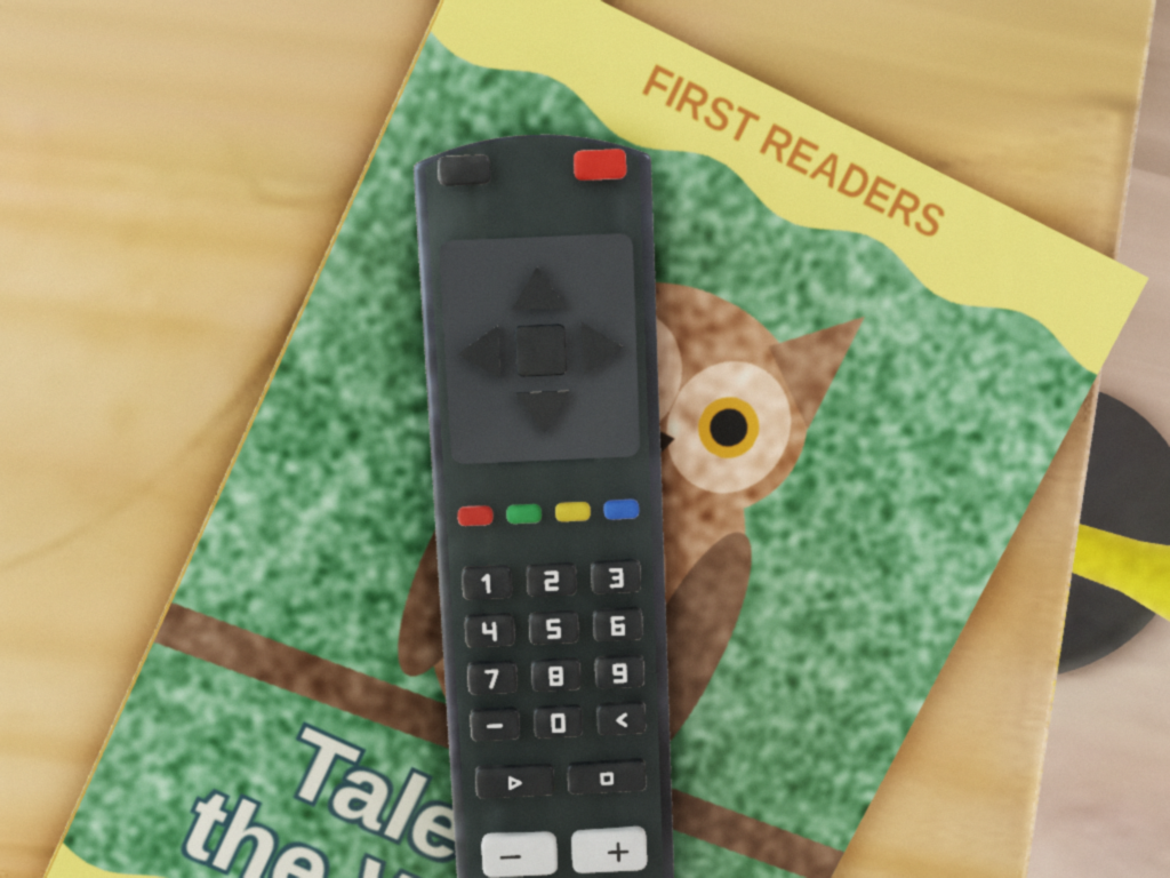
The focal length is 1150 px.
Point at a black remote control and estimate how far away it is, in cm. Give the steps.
Position in the image: (537, 700)
Opposite edges: (434, 511), (662, 504)
Size in pixels = √((662 − 434)² + (511 − 504)²) = 228 px
True size ≈ 3.7 cm
Distance = focal length × true size ÷ size in pixels = 1150 × 3.7 ÷ 228 = 18.7 cm
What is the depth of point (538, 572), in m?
0.184
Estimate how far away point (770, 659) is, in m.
0.204
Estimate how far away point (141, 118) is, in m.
0.199
